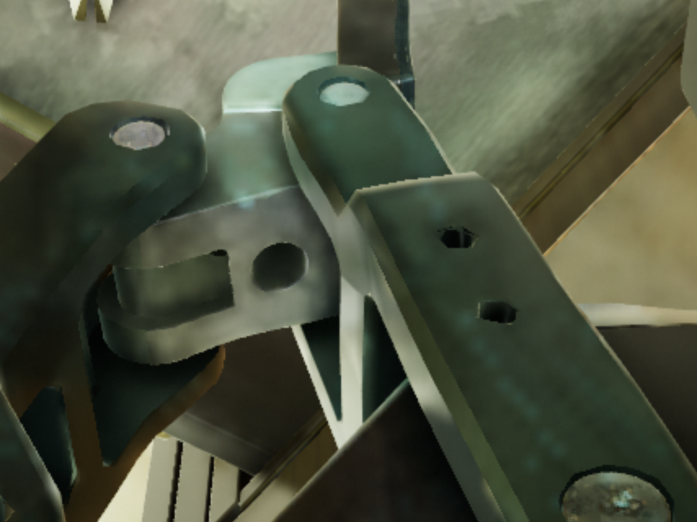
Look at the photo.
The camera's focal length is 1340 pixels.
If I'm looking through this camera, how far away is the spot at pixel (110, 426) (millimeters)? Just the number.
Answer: 121
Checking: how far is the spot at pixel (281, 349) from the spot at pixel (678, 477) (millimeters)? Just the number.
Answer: 313
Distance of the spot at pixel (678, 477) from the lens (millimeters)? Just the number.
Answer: 78
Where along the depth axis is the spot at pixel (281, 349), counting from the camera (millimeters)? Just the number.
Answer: 388
